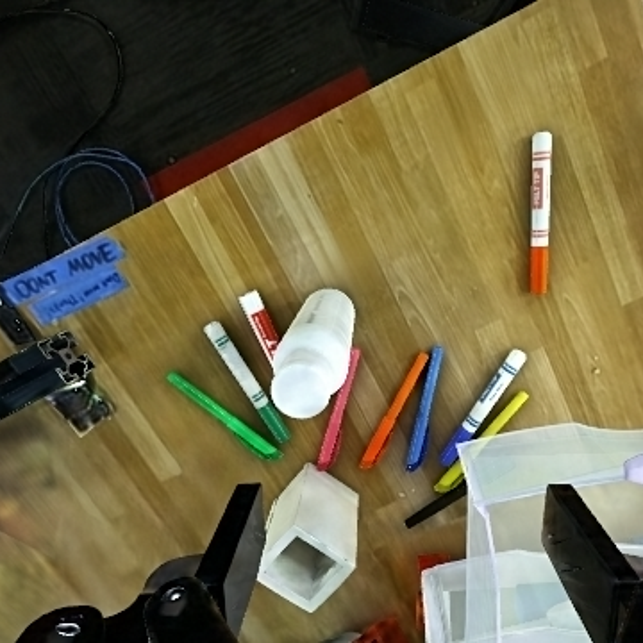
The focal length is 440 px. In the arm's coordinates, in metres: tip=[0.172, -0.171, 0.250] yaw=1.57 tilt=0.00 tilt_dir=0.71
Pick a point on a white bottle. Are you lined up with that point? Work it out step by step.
White bottle: pixel (329, 309)
Where the gripper would land: (381, 301)
Offset right in the image ≈ -0.041 m
Offset up in the image ≈ 0.011 m
Image right, in the arm's axes = (cos(yaw), sin(yaw)) = (cos(1.57), sin(1.57)) = (0.001, 1.000)
Image up, in the arm's axes = (-sin(yaw), cos(yaw)) = (-1.000, 0.001)
Move = offset right × image right + offset up × image up = -0.041 × (0.001, 1.000) + 0.011 × (-1.000, 0.001) = (-0.011, -0.041) m
Target = tip + move = (0.172, -0.171) + (-0.011, -0.041) = (0.161, -0.212) m
Distance to move = √((-0.011)² + (-0.041)²) = 0.042 m
Lined up (within 0.02 m)? 0.042 ≥ 0.02, so no
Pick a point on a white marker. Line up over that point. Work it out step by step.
White marker: pixel (229, 358)
Where the gripper would land: (381, 301)
Offset right in the image ≈ -0.143 m
Offset up in the image ≈ -0.052 m
Image right, in the arm's axes = (cos(yaw), sin(yaw)) = (cos(1.57), sin(1.57)) = (0.001, 1.000)
Image up, in the arm's axes = (-sin(yaw), cos(yaw)) = (-1.000, 0.001)
Move = offset right × image right + offset up × image up = -0.143 × (0.001, 1.000) + (-0.052) × (-1.000, 0.001) = (0.052, -0.143) m
Target = tip + move = (0.172, -0.171) + (0.052, -0.143) = (0.224, -0.314) m
Distance to move = √(0.052² + (-0.143)²) = 0.152 m
Lined up before moving (within 0.02 m)? 0.152 ≥ 0.02, so no
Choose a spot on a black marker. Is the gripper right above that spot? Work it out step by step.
Black marker: pixel (438, 506)
Where the gripper would land: (381, 301)
Offset right in the image ≈ 0.061 m
Offset up in the image ≈ -0.217 m
Image right, in the arm's axes = (cos(yaw), sin(yaw)) = (cos(1.57), sin(1.57)) = (0.001, 1.000)
Image up, in the arm's axes = (-sin(yaw), cos(yaw)) = (-1.000, 0.001)
Move = offset right × image right + offset up × image up = 0.061 × (0.001, 1.000) + (-0.217) × (-1.000, 0.001) = (0.217, 0.061) m
Target = tip + move = (0.172, -0.171) + (0.217, 0.061) = (0.389, -0.110) m
Distance to move = √(0.217² + 0.061²) = 0.225 m
Lined up (within 0.02 m)? 0.225 ≥ 0.02, so no
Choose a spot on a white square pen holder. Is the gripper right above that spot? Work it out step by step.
White square pen holder: pixel (318, 565)
Where the gripper would land: (381, 301)
Offset right in the image ≈ -0.060 m
Offset up in the image ≈ -0.251 m
Image right, in the arm's axes = (cos(yaw), sin(yaw)) = (cos(1.57), sin(1.57)) = (0.001, 1.000)
Image up, in the arm's axes = (-sin(yaw), cos(yaw)) = (-1.000, 0.001)
Move = offset right × image right + offset up × image up = -0.060 × (0.001, 1.000) + (-0.251) × (-1.000, 0.001) = (0.251, -0.060) m
Target = tip + move = (0.172, -0.171) + (0.251, -0.060) = (0.423, -0.231) m
Distance to move = √(0.251² + (-0.060)²) = 0.258 m
Lined up (within 0.02 m)? 0.258 ≥ 0.02, so no
